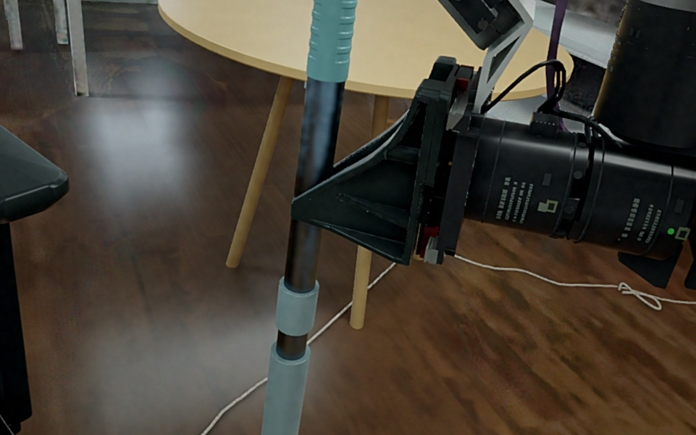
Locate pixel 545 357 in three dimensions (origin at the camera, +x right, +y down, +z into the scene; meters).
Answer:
(0.539, 0.380, 1.664)

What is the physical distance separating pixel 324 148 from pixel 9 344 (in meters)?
0.49

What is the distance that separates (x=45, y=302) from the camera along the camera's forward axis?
5.106 ft

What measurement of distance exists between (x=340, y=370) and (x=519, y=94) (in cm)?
77.6

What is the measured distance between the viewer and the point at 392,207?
0.34m

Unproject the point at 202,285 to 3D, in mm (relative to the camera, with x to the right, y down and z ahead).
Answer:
(-410, 191, 1710)

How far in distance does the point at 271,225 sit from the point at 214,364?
66.2 cm

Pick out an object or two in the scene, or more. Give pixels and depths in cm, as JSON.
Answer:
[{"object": "mop", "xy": [279, 425], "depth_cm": 45.9}, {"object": "white power cable", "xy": [634, 292], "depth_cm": 198.8}]

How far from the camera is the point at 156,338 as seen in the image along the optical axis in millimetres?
1505

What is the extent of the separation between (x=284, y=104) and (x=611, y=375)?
1128 mm

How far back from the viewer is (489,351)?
1648 mm

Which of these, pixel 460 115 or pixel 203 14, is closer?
pixel 460 115

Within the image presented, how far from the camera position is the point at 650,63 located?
10.59 inches

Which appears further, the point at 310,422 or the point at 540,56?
the point at 540,56

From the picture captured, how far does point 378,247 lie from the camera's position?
0.35 metres

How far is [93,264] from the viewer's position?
171.8 centimetres

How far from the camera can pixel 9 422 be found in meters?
0.70
